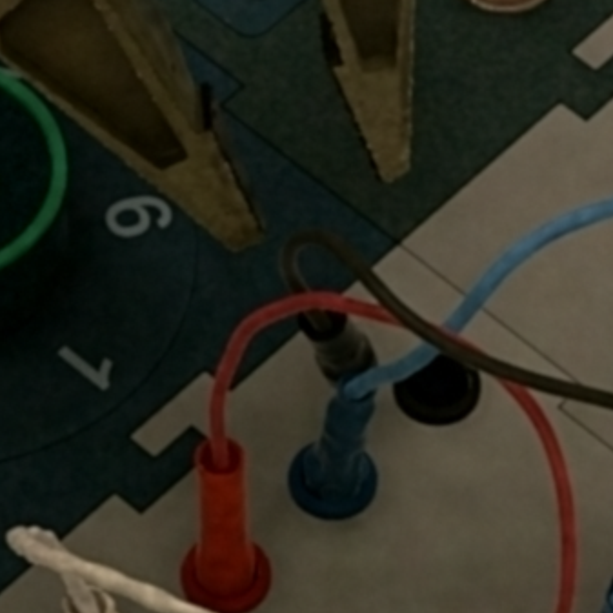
[request] How far off is the surface at (388, 146) from the blue plug near (342, 444)? I need it in centimetres. Tell me briefly.
[reply] Close to 5 centimeters.
[request] What is the depth value of the blue plug near (342, 444)? I need it in centimetres. Tell me briefly.
[reply] Looks like 76 centimeters.
[request] How far does the camera sit from the surface at (388, 146)? I need it in centimetres. Answer in a sentence.
[reply] The surface at (388, 146) sits about 73 centimeters away.
[request] Let me know the depth of the surface at (564, 328). I need it in centimetres. Tell me briefly.
[reply] About 79 centimeters.
[request] depth of the red plug near (215, 550)
I need it in centimetres. Answer in a sentence.
[reply] The red plug near (215, 550) sits about 75 centimeters away.
[request] how far away is the surface at (22, 311) from the camera in this shot
I need it in centimetres. Tell me briefly.
[reply] Roughly 79 centimeters from the viewpoint.
